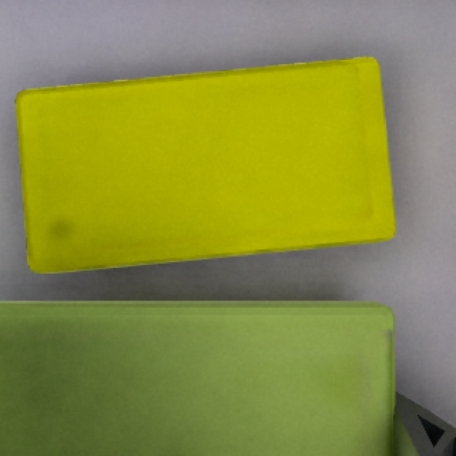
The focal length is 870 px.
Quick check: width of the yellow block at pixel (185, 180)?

Roughly 3.0 centimetres.

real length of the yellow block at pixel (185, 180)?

Roughly 6.0 centimetres.

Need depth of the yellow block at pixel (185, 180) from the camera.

Roughly 14.0 centimetres.

